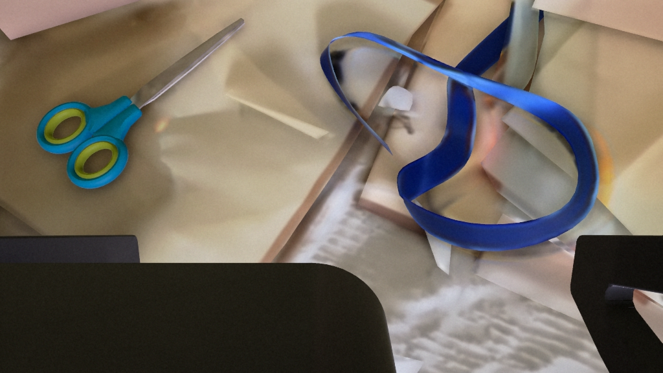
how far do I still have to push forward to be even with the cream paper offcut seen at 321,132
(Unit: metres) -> 0.215 metres more.
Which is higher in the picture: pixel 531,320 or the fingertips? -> In the picture, the fingertips appear higher than pixel 531,320.
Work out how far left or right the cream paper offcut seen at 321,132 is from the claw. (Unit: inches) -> Close to 0.5 inches left.
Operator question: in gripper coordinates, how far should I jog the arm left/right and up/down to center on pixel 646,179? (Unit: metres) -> Move the gripper 0.179 metres right and 0.031 metres down.
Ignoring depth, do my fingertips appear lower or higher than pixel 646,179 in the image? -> The fingertips are lower in the image.
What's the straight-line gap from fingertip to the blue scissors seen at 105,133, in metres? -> 0.260 metres, roughly.
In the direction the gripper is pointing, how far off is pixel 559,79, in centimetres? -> About 23.2 centimetres.
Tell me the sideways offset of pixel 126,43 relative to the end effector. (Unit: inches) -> Should be 5.8 inches left.
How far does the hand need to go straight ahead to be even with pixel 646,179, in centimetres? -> 18.5 centimetres forward.
